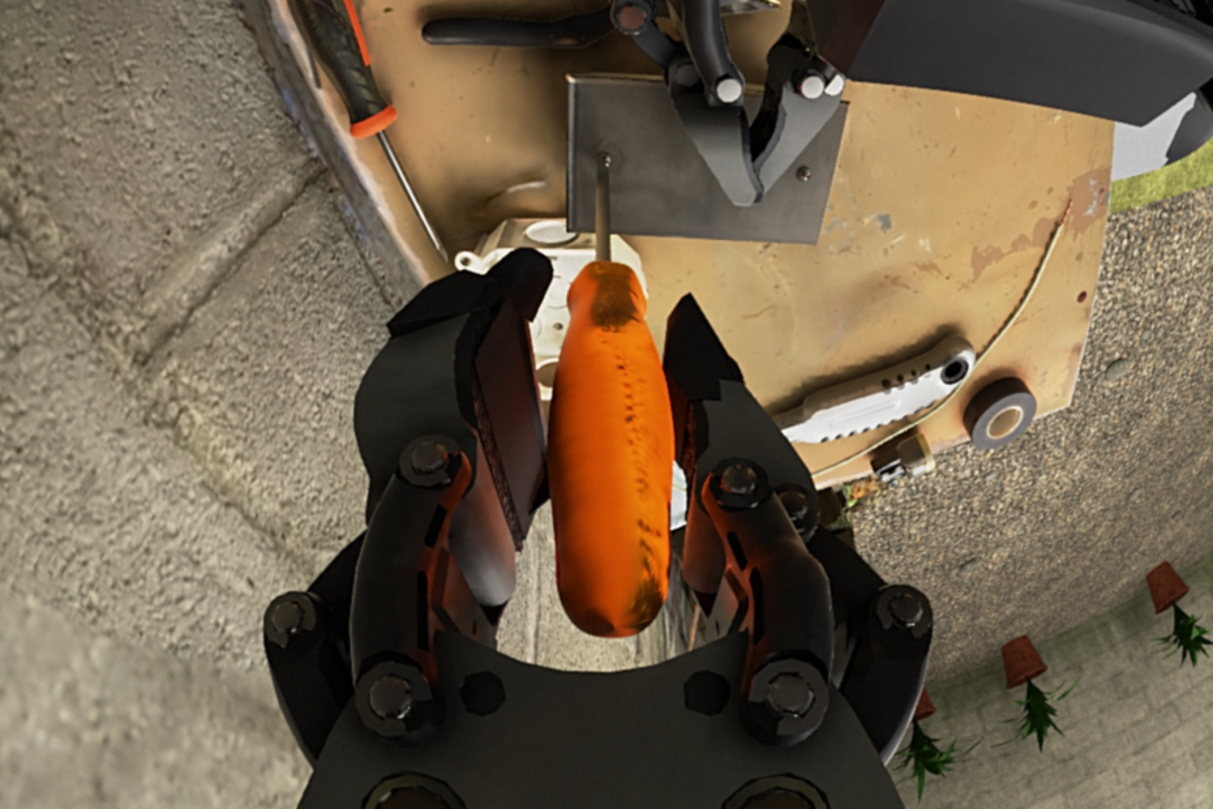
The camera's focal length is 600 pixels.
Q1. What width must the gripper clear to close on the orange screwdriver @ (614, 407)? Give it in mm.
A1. roughly 21 mm

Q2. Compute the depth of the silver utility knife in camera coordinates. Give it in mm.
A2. About 337 mm.

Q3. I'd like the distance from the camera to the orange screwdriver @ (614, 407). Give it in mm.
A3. 96 mm or so.

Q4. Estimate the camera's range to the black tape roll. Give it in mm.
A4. Around 350 mm.

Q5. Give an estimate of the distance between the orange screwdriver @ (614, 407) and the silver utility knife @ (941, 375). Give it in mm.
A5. 321 mm

